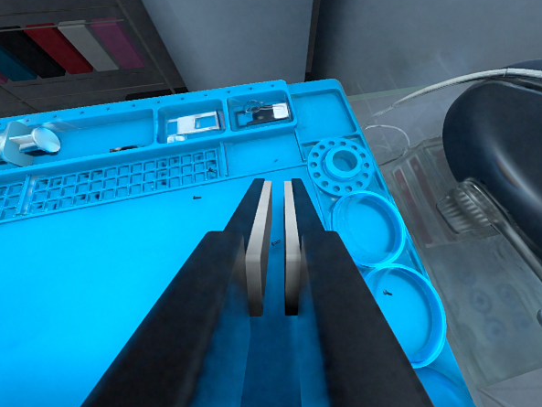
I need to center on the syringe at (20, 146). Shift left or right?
Left.
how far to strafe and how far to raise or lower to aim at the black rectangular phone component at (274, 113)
0.003 m to the left; 0.034 m up.
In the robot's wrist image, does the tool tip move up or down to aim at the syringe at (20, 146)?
Up.
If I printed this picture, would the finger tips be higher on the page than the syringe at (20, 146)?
No.
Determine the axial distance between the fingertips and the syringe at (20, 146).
~0.040 m.
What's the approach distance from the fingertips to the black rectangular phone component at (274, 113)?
~0.065 m.
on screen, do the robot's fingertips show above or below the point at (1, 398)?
Above.
